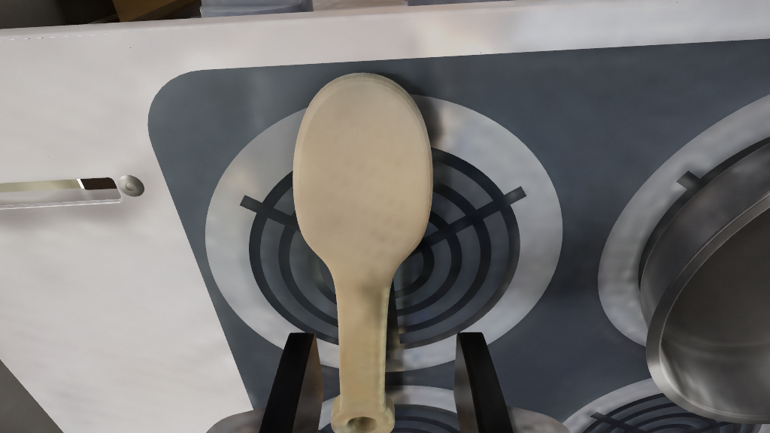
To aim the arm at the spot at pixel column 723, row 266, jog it 5 inches to the right and 0 inches up.
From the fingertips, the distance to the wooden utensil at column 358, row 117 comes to 3 inches.
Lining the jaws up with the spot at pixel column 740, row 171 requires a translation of 4 inches to the right and 2 inches up.
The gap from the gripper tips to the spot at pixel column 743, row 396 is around 6 inches.
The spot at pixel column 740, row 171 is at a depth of 5 inches.
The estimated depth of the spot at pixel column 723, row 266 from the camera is 6 inches.
